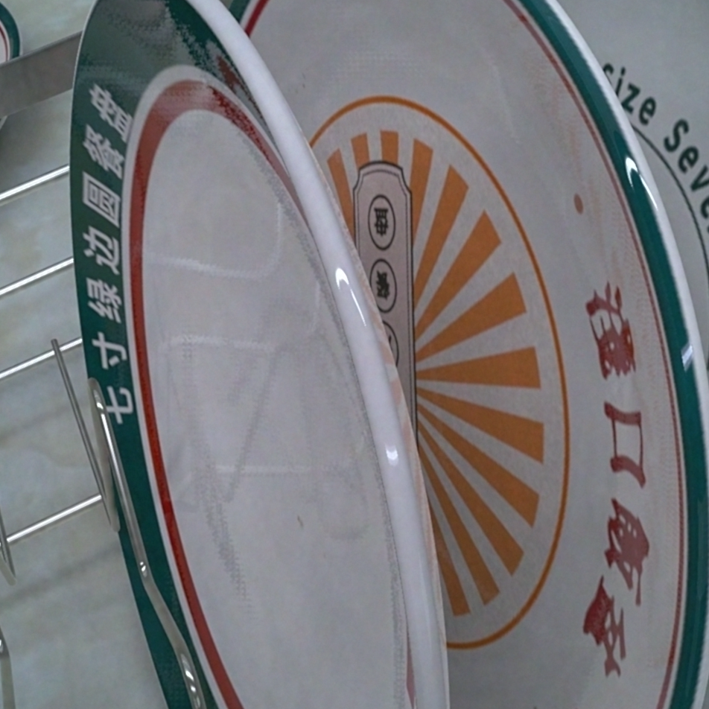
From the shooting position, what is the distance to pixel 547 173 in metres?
0.131

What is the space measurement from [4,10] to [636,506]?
39.2cm

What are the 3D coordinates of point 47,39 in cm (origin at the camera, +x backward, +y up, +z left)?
(-45.7, 15.9, 15.5)

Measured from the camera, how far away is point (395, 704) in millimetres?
132

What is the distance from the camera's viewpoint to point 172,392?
0.739 feet

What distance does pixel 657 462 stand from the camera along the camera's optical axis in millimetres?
113

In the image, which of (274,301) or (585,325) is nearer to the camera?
(585,325)

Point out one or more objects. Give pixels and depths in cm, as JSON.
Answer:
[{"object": "silver wire dish rack", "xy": [153, 592], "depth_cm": 18.0}]

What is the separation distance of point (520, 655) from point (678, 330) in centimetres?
8.3

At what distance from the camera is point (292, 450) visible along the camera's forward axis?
0.158 m

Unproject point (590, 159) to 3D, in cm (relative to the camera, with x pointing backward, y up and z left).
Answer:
(-11.2, 2.4, -2.9)

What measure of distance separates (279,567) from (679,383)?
0.100 metres

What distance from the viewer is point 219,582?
21.8 centimetres

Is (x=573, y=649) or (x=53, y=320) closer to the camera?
(x=573, y=649)

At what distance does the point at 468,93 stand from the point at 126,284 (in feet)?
0.374

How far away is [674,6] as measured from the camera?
14.8 cm

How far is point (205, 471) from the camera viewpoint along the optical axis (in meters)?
0.214

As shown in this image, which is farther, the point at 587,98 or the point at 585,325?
the point at 585,325
